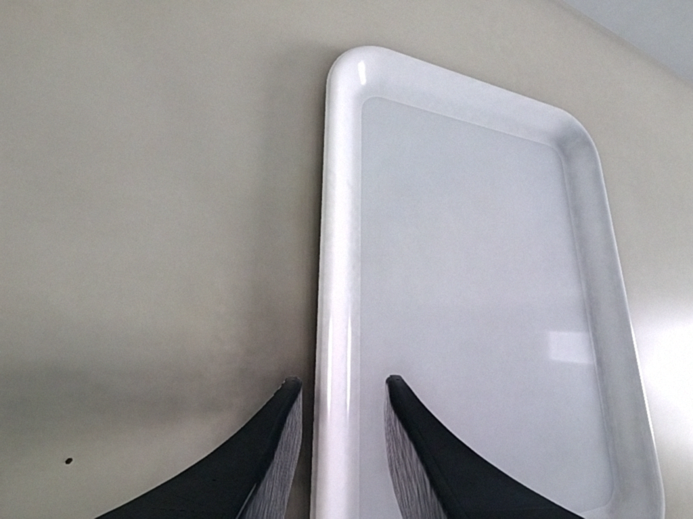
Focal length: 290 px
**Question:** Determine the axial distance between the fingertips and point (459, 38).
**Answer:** 13.0cm.

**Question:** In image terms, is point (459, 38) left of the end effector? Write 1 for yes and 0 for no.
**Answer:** 0

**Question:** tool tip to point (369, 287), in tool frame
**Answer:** 1.2cm to the right, then 3.0cm up, then 4.0cm forward.

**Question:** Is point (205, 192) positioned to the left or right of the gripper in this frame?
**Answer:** Left.

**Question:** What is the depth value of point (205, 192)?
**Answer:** 12.4cm.

